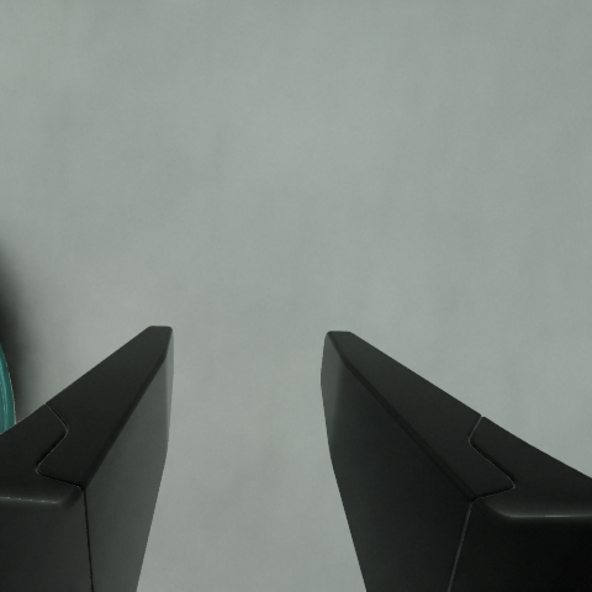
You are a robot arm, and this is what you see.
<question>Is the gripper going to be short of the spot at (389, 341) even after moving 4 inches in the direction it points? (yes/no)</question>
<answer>yes</answer>
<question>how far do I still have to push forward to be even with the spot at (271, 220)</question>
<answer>about 6.7 inches</answer>
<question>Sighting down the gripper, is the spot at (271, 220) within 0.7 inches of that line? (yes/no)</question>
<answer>no</answer>
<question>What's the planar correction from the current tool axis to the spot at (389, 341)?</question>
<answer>right: 2.5 inches, then down: 2.7 inches</answer>
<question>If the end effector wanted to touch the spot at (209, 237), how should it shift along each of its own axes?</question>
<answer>left: 0.4 inches, then down: 1.7 inches, then forward: 7.0 inches</answer>
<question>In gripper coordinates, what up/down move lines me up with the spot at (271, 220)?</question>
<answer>down: 1.2 inches</answer>
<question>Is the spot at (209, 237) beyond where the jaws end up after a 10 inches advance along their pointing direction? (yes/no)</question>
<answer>no</answer>
